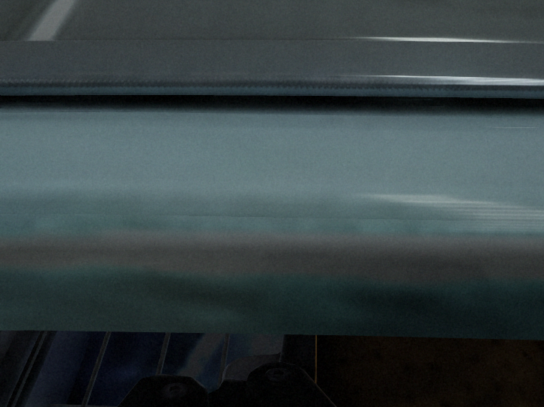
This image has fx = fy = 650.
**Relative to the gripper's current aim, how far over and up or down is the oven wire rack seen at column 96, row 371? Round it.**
Left: 0.09 meters / down: 0.02 meters

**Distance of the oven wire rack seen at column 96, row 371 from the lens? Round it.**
0.18 meters

